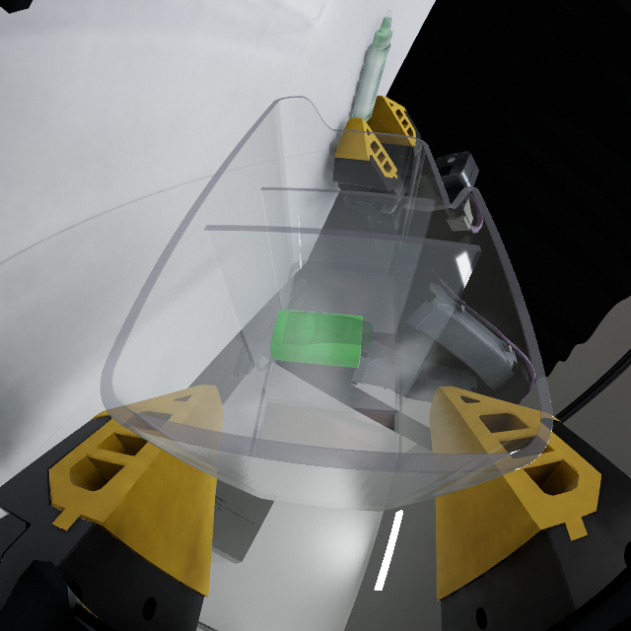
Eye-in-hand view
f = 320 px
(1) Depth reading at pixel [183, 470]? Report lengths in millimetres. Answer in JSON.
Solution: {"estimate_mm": 66}
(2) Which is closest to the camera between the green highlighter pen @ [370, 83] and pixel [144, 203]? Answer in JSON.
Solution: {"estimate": "pixel [144, 203]"}
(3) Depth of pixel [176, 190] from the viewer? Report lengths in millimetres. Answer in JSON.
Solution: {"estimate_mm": 116}
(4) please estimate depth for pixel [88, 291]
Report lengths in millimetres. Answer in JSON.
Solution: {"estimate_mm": 96}
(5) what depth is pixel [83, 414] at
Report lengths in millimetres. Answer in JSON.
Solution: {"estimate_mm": 125}
